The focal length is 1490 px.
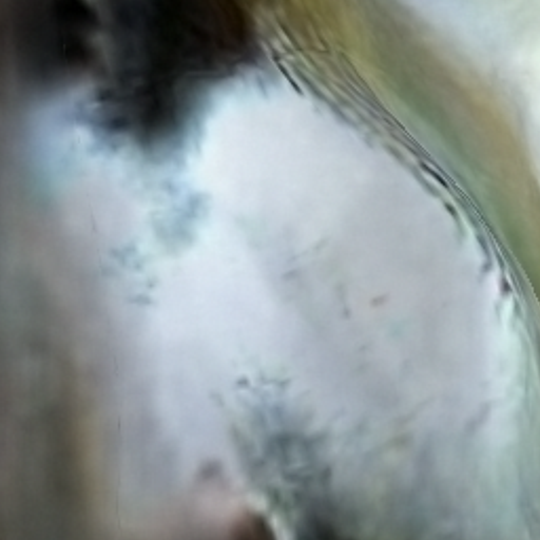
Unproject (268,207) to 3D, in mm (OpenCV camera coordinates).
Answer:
(0, -5, 113)

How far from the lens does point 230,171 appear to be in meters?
0.112

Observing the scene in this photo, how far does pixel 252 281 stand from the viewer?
0.366ft

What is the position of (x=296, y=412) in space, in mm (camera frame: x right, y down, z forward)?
(2, 10, 107)

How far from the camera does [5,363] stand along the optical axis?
0.355ft

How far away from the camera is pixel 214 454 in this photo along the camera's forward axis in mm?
101

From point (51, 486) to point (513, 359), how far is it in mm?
34

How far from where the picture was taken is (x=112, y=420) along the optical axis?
0.329 ft

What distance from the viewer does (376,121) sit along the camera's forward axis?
11.3 centimetres

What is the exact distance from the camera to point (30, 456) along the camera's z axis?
4.09 inches

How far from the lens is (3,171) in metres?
0.110

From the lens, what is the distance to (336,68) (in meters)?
0.116

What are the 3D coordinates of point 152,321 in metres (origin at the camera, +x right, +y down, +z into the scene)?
(-0.008, 0.004, 0.105)
